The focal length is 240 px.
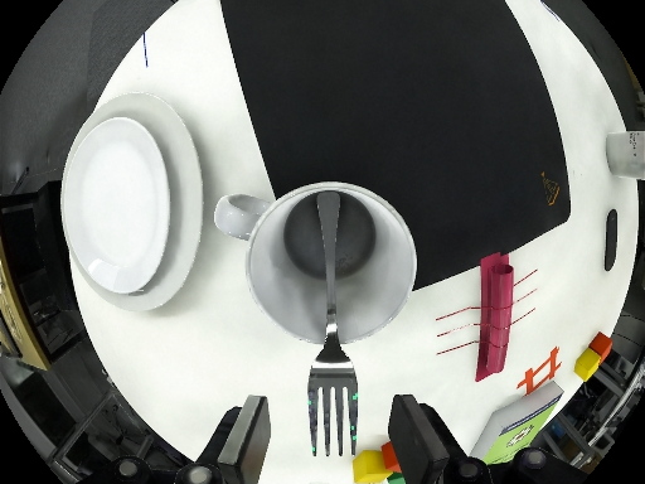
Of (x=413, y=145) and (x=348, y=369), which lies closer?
(x=348, y=369)

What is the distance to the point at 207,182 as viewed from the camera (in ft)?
0.686

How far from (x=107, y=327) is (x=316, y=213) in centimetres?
35.5

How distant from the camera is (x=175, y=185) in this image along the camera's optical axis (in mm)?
196

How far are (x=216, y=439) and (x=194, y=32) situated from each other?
1.079ft

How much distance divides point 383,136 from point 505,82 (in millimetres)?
178

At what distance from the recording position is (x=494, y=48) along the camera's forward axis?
16.9cm

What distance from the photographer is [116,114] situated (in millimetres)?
171

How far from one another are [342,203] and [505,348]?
10.53 inches

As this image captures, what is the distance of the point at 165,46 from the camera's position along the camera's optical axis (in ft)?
0.562

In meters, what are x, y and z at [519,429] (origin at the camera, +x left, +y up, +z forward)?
(-0.381, -0.361, 0.259)

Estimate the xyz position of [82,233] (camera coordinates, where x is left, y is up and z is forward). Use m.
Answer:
(0.297, 0.010, 0.198)

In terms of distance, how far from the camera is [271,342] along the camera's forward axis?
0.247 m

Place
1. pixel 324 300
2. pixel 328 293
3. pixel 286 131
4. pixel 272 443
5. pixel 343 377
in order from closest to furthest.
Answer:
1. pixel 343 377
2. pixel 328 293
3. pixel 324 300
4. pixel 286 131
5. pixel 272 443

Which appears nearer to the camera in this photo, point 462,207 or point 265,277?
point 265,277

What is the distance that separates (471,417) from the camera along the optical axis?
0.293 m

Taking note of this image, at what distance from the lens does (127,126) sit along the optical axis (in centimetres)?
17.0
